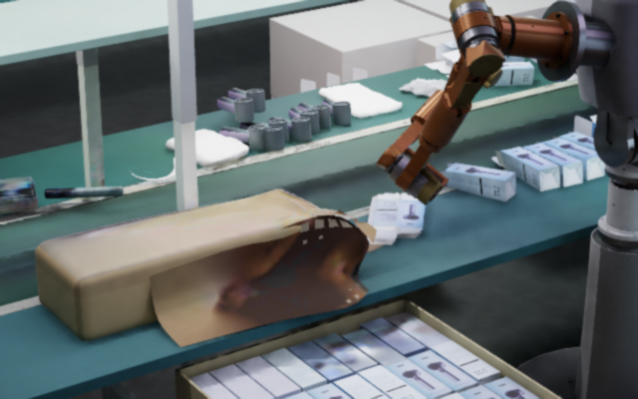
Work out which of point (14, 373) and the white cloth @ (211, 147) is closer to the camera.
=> Point (14, 373)
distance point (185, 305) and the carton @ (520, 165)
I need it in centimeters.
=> Approx. 105 cm
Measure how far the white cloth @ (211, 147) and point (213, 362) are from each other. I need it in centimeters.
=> Approx. 97 cm
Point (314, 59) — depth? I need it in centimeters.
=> Approx. 539 cm
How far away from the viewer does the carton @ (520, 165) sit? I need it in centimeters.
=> Approx. 376 cm
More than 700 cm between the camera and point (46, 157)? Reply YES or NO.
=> NO
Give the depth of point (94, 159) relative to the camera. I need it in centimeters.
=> Approx. 366 cm
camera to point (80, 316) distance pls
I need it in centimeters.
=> Approx. 300 cm
